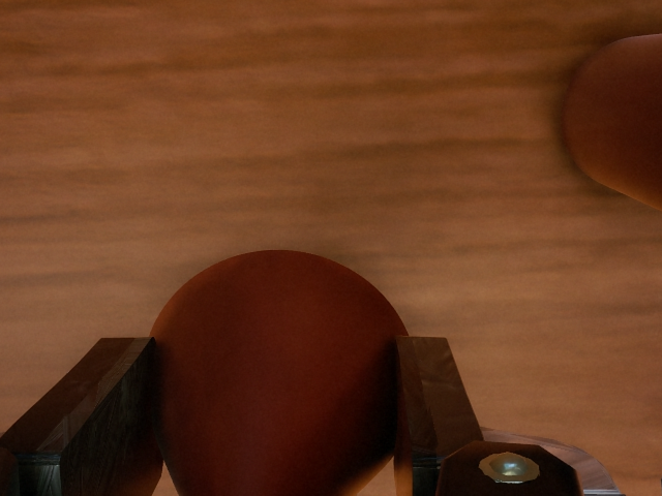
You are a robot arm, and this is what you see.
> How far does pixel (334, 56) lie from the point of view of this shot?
13.7 cm
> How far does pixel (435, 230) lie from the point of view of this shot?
14.4 cm
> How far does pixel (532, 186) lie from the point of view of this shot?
14.2 cm
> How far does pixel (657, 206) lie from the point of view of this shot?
10.8 cm
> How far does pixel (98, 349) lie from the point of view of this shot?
10.1 cm
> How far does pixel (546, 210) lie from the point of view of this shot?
14.3 cm
